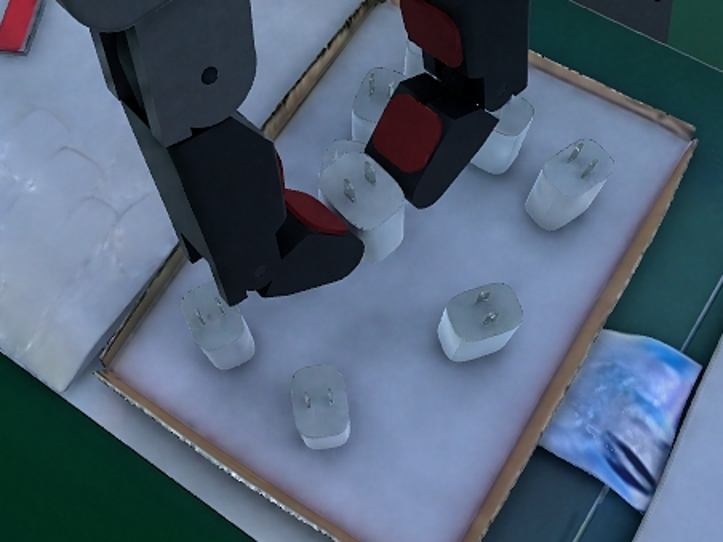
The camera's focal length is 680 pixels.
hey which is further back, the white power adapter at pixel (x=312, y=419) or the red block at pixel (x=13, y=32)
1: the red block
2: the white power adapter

1

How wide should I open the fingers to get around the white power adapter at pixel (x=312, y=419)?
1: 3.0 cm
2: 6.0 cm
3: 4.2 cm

1

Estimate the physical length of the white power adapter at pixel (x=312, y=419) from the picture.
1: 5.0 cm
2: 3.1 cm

1

